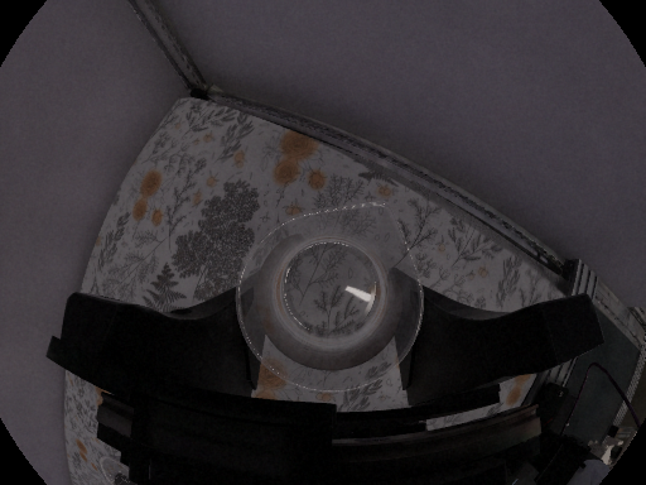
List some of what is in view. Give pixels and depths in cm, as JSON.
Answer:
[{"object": "clear glass carafe", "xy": [304, 306], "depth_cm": 21.7}]

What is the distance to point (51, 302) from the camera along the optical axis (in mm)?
224

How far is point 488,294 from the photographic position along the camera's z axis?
0.889ft

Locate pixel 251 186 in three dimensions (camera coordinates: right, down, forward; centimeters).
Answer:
(-8.7, -6.8, 29.5)

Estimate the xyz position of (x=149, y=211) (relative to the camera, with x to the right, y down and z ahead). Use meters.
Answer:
(-0.243, -0.043, 0.295)

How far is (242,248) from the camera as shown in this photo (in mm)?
286

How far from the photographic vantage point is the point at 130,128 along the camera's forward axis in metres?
0.276

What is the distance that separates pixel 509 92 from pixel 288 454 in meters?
0.251

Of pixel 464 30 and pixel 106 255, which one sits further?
pixel 106 255

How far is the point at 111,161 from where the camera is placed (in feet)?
0.890

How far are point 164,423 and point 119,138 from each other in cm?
40.9

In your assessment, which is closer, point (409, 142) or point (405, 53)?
point (405, 53)

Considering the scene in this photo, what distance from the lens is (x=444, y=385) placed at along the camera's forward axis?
0.228 feet

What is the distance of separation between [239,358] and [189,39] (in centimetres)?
38.6

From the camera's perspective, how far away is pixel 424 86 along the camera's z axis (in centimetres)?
19.5

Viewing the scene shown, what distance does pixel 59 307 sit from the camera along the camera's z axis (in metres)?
0.244

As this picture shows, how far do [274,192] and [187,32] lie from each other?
0.263 metres

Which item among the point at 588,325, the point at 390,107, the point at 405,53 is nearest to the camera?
the point at 588,325
